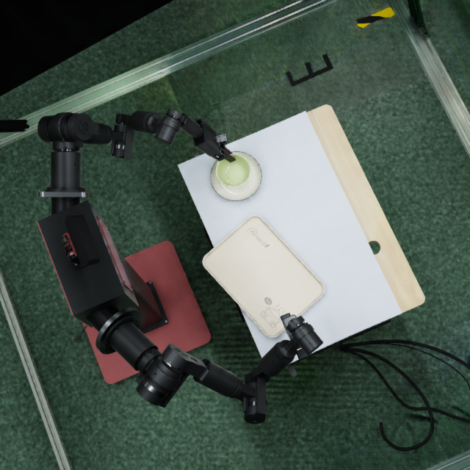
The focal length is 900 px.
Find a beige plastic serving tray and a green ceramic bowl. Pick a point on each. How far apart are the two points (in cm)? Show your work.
Beige plastic serving tray: pixel (234, 264), depth ~ 315.7 cm
Green ceramic bowl: pixel (239, 172), depth ~ 320.1 cm
Gap across the image ~ 32.8 cm
Depth gap = 320.1 - 315.7 = 4.4 cm
Distance = sqrt(gap across the image**2 + depth gap**2) = sqrt(32.8**2 + 4.4**2) = 33.1 cm
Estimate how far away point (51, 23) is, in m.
3.625
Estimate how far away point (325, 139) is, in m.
3.270
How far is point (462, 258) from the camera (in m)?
3.735
